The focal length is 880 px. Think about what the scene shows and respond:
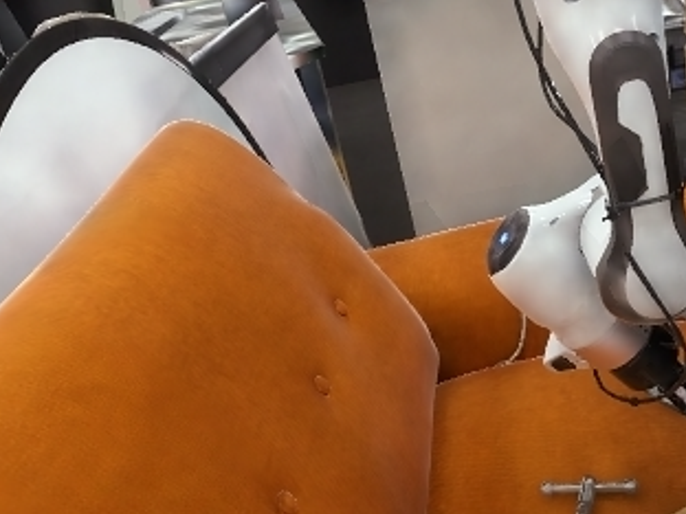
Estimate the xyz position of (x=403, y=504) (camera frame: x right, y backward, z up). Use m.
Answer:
(0.067, -0.950, -0.263)

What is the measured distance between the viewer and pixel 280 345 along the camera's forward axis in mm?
945

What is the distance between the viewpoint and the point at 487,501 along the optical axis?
1.043 meters

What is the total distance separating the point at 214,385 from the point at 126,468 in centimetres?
14.1

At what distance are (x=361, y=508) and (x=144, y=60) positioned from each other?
2.526 ft

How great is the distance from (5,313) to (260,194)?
414 millimetres

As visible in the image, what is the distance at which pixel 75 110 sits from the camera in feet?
3.724

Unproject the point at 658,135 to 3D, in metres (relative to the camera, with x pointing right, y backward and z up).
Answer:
(0.250, -0.669, 0.097)

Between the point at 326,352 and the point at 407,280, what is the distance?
1.249 ft

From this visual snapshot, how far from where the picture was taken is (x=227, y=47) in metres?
1.764

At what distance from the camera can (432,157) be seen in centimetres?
146.1

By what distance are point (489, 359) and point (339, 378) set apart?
419 mm

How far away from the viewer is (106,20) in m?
1.267

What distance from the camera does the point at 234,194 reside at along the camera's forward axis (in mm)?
1120

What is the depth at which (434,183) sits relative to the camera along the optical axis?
1.480m

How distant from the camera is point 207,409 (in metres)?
0.815

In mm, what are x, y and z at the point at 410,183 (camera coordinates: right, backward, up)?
(115, -1484, 123)
